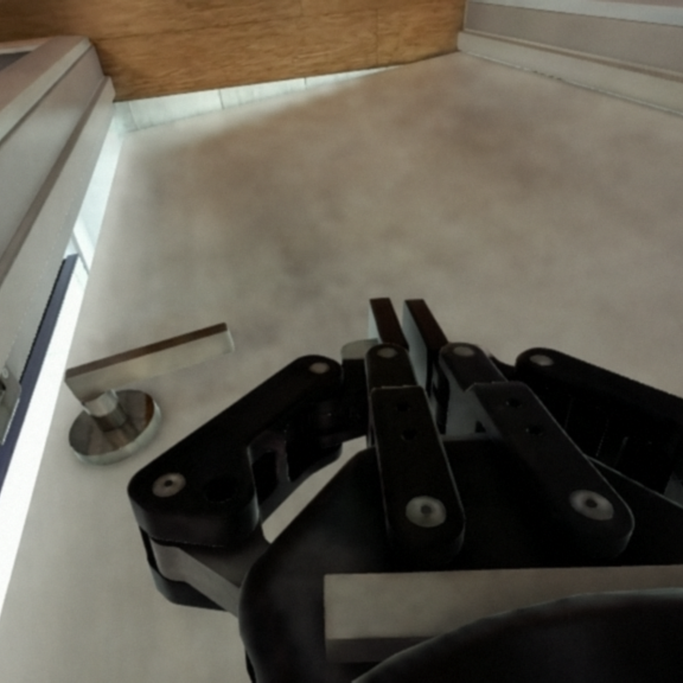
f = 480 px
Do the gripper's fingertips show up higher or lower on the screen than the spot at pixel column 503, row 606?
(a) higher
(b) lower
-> a
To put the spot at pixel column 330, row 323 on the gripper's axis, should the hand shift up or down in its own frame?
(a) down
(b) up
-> a
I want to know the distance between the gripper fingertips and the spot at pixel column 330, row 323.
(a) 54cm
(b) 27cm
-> b
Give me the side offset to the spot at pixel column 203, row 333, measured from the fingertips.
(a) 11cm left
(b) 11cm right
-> a
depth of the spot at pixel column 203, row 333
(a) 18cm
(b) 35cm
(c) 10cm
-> b
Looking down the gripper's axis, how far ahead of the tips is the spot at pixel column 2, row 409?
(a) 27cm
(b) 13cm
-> b
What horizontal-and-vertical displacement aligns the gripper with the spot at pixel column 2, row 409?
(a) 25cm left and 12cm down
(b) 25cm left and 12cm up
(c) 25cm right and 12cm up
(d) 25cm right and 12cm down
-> a
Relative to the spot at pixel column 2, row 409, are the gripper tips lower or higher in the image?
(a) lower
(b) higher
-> b
